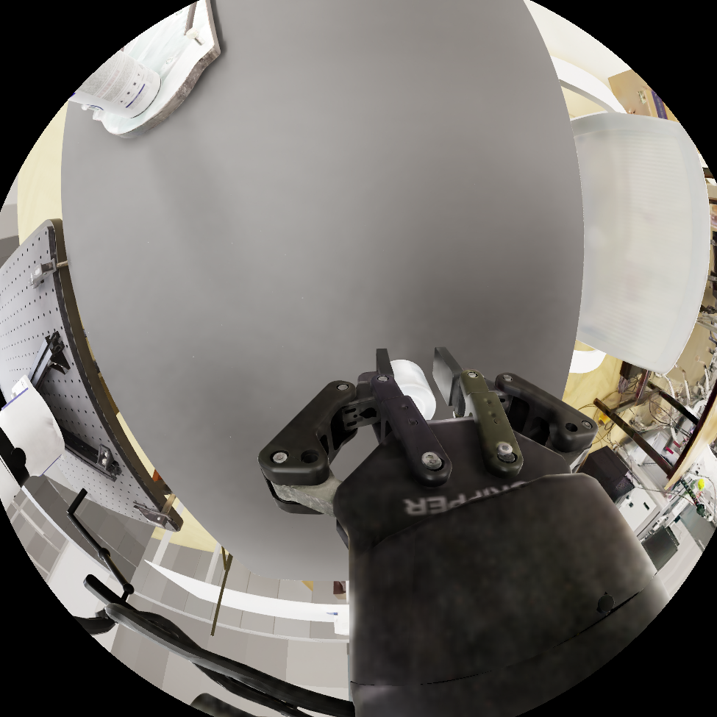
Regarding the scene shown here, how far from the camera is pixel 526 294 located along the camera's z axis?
0.251m

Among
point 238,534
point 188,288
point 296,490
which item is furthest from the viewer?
point 238,534

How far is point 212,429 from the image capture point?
1.052ft

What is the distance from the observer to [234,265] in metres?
0.235

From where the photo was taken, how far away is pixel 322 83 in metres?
0.158

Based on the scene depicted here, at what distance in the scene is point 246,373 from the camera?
0.285 m

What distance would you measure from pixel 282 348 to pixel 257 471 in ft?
0.675

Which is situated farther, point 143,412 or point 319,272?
point 143,412

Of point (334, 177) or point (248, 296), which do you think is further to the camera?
point (248, 296)

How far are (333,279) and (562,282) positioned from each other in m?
0.262

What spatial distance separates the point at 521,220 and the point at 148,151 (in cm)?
41.3

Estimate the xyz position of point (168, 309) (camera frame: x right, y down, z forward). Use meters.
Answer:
(-0.215, -0.055, 0.249)

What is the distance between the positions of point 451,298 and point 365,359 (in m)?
0.108

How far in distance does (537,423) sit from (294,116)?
0.302 metres

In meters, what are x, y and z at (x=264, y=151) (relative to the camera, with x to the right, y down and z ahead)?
(-0.089, -0.192, 0.188)

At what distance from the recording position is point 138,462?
37.3 cm

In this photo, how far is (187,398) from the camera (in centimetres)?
29.9

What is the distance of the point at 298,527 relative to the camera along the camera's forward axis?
0.424 m

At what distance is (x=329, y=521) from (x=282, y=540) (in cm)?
14.0

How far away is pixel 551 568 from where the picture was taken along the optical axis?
0.023m

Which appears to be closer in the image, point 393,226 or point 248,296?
point 393,226

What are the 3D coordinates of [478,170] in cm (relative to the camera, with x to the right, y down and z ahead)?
(11.4, -18.1, 19.8)

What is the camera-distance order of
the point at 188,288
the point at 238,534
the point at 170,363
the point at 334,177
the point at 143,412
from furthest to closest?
the point at 238,534 → the point at 143,412 → the point at 170,363 → the point at 188,288 → the point at 334,177
